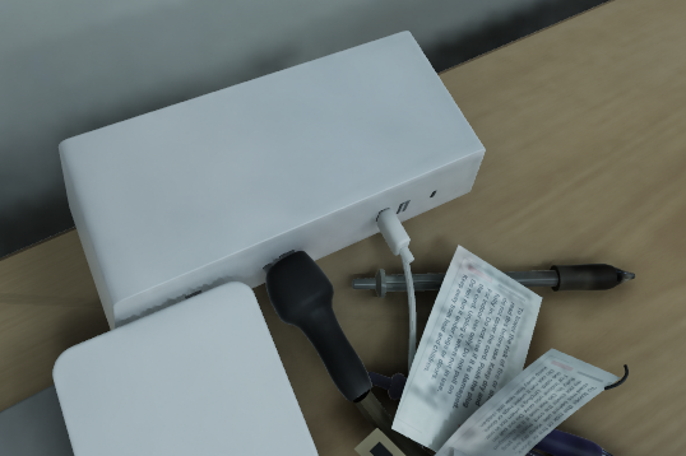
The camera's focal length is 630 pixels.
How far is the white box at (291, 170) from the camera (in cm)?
26.5
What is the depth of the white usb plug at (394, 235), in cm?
28.4
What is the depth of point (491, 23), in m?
0.614
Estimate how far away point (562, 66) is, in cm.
39.5
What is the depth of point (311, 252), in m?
0.294
